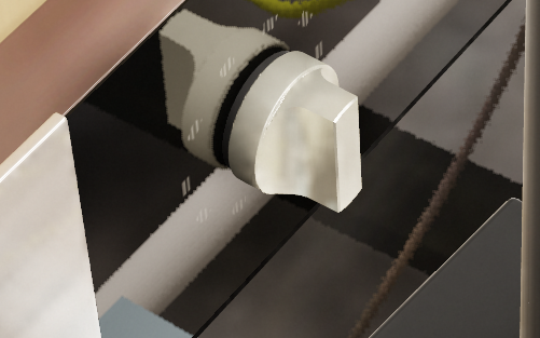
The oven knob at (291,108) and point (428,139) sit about 13 cm from each other.
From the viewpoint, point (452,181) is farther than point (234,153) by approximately 15 cm.
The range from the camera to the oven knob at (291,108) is 66 cm.
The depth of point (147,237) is 66 cm.
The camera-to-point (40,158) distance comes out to 60 cm.
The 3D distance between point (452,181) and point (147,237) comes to 18 cm.
